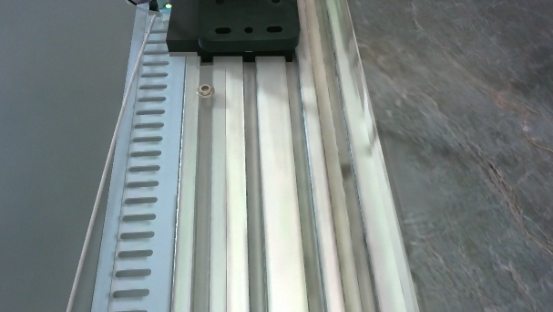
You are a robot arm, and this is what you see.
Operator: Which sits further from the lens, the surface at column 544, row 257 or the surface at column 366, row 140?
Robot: The surface at column 366, row 140
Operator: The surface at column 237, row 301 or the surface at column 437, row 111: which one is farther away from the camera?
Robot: The surface at column 437, row 111
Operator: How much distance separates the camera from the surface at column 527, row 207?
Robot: About 28.7 cm
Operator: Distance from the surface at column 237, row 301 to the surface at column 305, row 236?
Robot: About 5.5 cm
